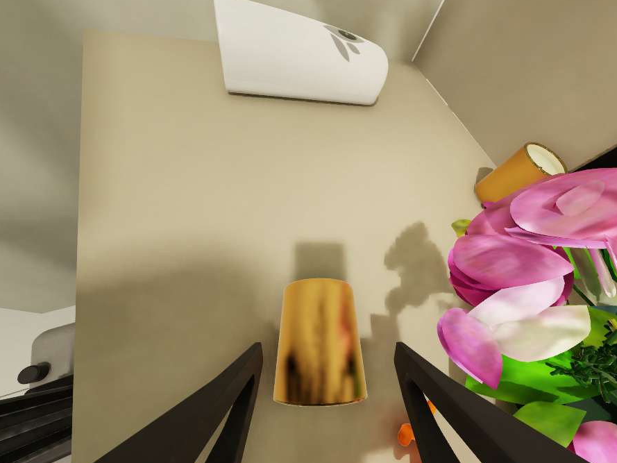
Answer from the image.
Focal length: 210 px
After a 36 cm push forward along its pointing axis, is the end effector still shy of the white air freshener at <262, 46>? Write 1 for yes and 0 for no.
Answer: 0
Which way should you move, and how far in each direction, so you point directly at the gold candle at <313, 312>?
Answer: Left 0.8 cm, then up 1.9 cm.
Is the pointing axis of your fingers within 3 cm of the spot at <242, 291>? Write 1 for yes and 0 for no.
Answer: 0
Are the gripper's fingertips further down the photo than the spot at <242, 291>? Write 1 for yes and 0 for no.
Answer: 1.
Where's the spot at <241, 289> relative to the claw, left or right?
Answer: Left.
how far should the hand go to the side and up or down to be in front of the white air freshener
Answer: Left 6.2 cm, then up 20.9 cm.
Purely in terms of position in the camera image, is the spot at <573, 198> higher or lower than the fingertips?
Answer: Higher.
